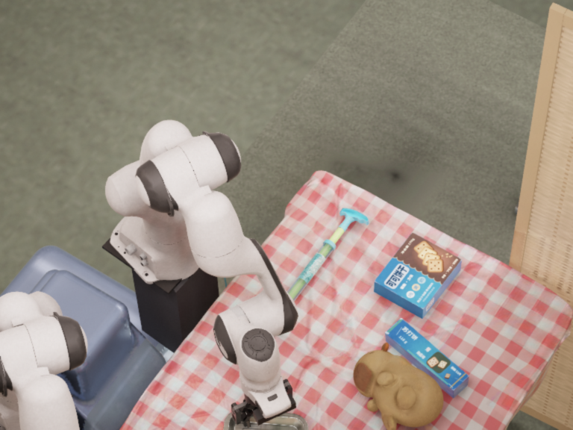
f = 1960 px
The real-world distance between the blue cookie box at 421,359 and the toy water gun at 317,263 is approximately 0.35 m.
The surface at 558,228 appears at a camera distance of 4.32 m.
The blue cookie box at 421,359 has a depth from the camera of 4.36 m.
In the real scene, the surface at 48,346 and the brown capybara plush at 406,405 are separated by 0.88 m, point to point.
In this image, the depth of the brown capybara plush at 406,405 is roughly 4.22 m.
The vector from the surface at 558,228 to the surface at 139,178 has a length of 0.99 m.
